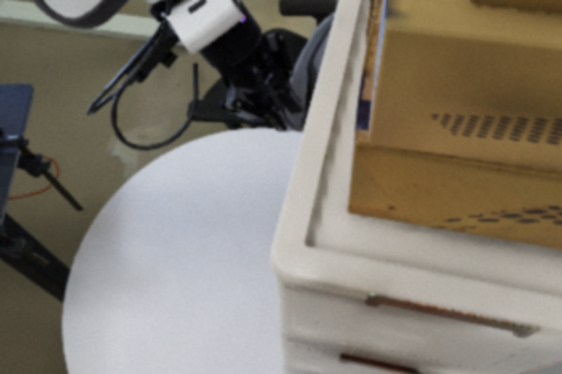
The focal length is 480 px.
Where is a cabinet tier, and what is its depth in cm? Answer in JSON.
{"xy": [472, 355], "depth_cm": 50.2}
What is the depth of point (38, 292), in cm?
183.8
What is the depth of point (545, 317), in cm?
37.9
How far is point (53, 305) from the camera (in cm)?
181.8
